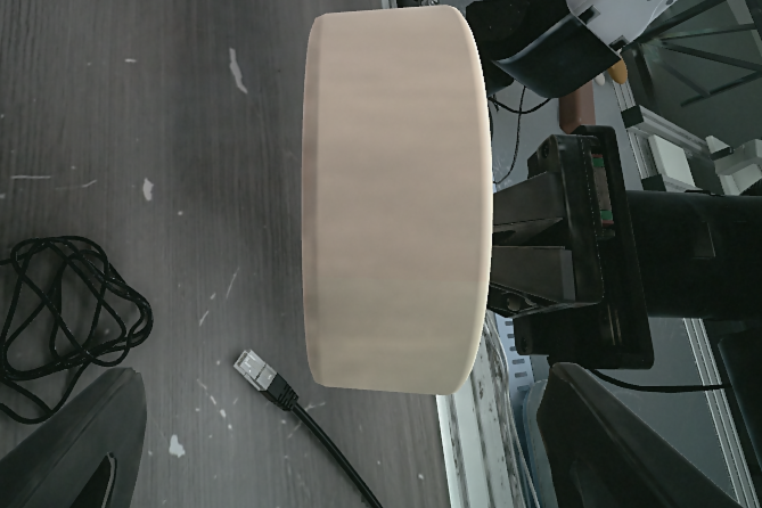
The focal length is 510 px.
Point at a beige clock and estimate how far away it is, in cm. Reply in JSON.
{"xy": [434, 204], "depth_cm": 10.5}
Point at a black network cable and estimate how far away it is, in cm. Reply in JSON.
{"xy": [285, 401], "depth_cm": 29.1}
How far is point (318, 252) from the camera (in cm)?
10.8
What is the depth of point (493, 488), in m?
0.387
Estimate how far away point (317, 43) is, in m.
0.122
